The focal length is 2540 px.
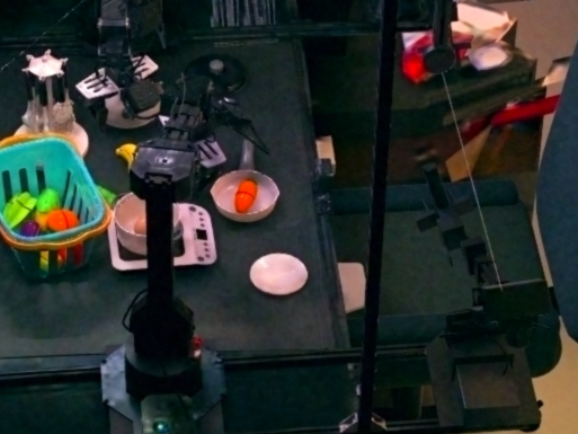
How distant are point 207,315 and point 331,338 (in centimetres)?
21.7

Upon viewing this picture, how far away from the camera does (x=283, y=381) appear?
4.24 metres

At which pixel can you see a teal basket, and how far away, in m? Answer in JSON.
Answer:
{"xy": [61, 156], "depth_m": 4.470}

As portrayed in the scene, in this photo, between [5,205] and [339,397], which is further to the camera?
[5,205]

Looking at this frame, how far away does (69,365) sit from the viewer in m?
4.25

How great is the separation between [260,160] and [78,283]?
44.7cm

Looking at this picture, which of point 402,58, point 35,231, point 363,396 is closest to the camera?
point 363,396

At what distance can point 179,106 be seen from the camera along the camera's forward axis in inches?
162.49

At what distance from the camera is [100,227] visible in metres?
4.31

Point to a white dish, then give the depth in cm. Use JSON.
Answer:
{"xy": [270, 269], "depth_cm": 441.7}

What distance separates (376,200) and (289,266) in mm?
673

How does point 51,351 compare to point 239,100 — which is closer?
point 51,351

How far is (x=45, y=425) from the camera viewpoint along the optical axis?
13.631 ft

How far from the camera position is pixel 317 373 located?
167.29 inches

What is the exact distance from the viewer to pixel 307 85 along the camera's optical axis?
15.676 feet

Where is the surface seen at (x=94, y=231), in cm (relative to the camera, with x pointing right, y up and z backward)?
(-33.0, -2.5, -430.2)

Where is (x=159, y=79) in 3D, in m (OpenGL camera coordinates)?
(-0.244, 0.259, -4.780)

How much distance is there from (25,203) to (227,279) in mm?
386

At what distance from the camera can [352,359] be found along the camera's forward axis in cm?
426.5
